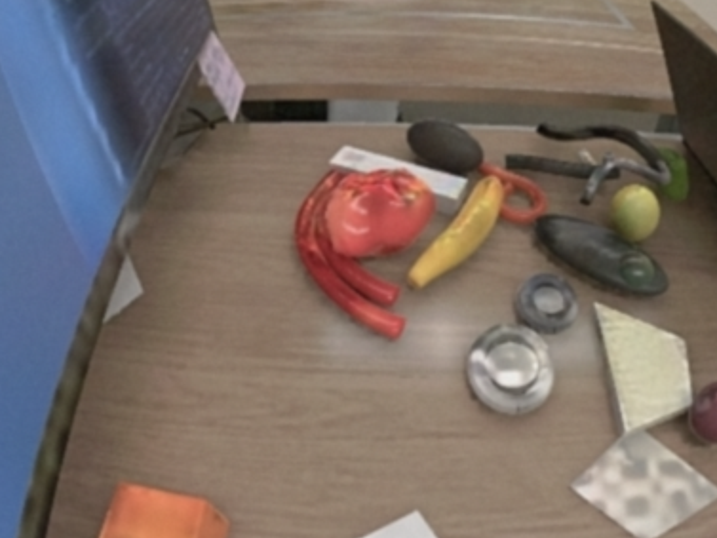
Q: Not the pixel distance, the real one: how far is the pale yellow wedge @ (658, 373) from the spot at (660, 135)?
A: 41.4 centimetres
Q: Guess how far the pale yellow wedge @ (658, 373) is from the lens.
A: 39.4 centimetres
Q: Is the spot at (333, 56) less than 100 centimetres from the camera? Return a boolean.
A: True
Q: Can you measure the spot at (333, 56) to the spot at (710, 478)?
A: 67.9 centimetres
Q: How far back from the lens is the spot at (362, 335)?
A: 45.7 centimetres
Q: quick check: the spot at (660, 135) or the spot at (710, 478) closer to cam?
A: The spot at (710, 478)
